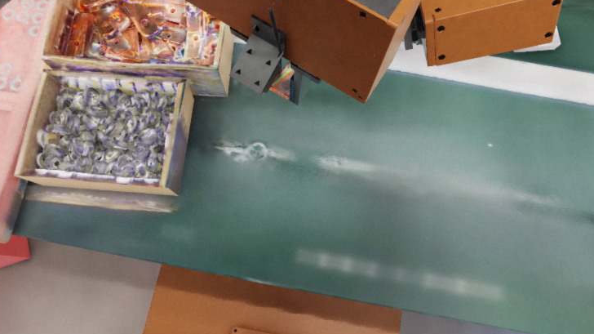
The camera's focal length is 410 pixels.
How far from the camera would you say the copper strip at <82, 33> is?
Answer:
approx. 0.497 m
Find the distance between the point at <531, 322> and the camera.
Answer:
approx. 0.450 m
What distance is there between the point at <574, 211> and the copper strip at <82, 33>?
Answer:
approx. 0.627 m
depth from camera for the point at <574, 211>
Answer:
approx. 0.485 m
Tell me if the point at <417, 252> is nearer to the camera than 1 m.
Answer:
yep
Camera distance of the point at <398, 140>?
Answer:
approx. 0.509 m
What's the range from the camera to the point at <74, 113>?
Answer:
approx. 0.494 m
